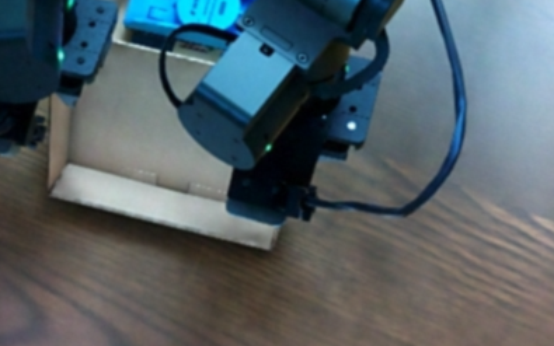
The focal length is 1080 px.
The distance between the lens and the surface at column 31, row 269 is 92.3 cm.
As for the surface at column 104, row 21 and the surface at column 243, row 167, the farther away is the surface at column 104, row 21.
The surface at column 435, row 303 is at a depth of 91.3 cm.
Depth-wise, of the surface at column 323, row 58 and the surface at column 63, row 311, the nearer is the surface at column 323, row 58.
The surface at column 323, row 58 and the surface at column 243, row 167 are 8.3 cm apart.
The distance separating the surface at column 307, row 2 and the surface at column 104, row 21 is roughly 22.0 cm.
The 3D distance between the surface at column 435, row 303 and the surface at column 63, row 311 comes to 31.6 cm.
The range from the camera to the surface at column 307, row 2 is 59.3 cm.
